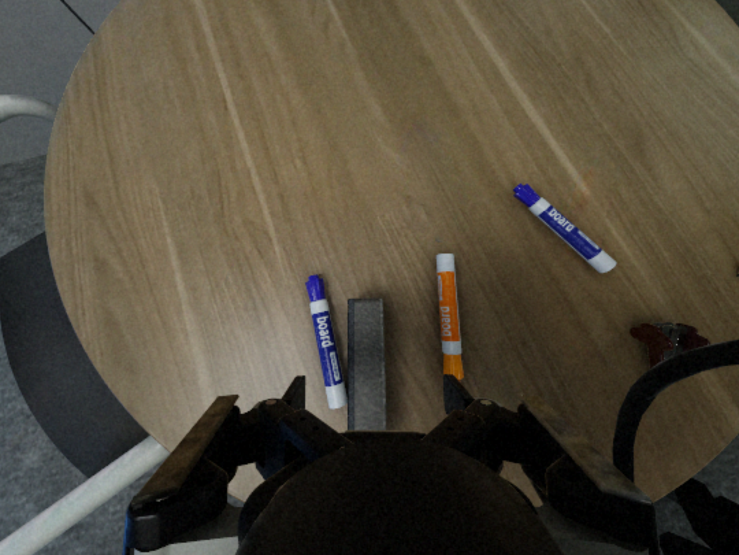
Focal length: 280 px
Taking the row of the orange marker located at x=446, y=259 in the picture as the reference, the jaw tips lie below it.
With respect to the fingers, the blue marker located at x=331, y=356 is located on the left.
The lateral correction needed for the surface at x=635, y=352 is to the right.
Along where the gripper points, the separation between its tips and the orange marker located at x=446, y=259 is 8.1 centimeters.
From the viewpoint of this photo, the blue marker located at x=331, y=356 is 25.4 centimeters away.
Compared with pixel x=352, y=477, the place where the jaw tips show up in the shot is higher.
